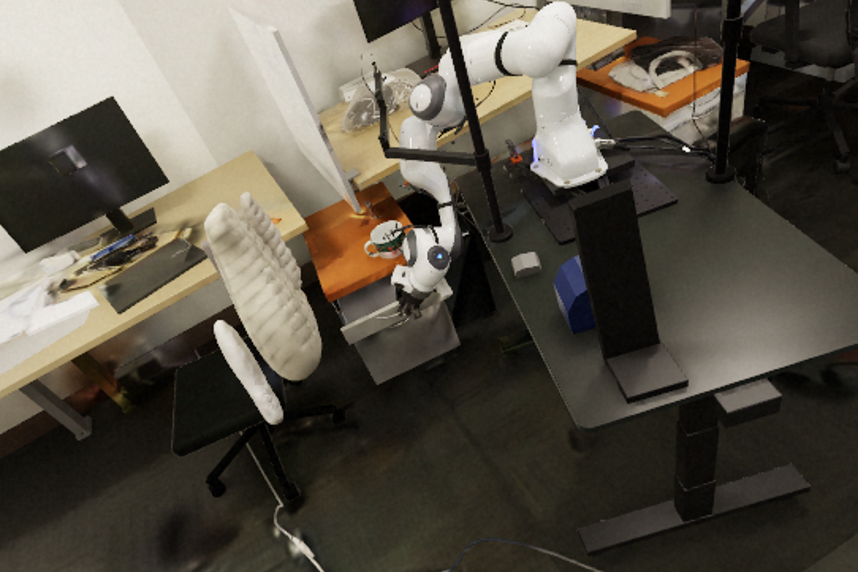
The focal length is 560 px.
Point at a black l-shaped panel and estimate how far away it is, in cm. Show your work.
Location: (615, 322)
Edges: (590, 302), (648, 285)
Size in pixels = sqrt((648 - 590)**2 + (302 - 285)**2) = 60 px
Real size ~ 10.2 cm
Distance from the camera = focal length * real size / size in pixels = 560 * 10.2 / 60 = 95.2 cm
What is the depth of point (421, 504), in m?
1.901
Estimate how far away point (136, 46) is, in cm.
213.1
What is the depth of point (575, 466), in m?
1.818
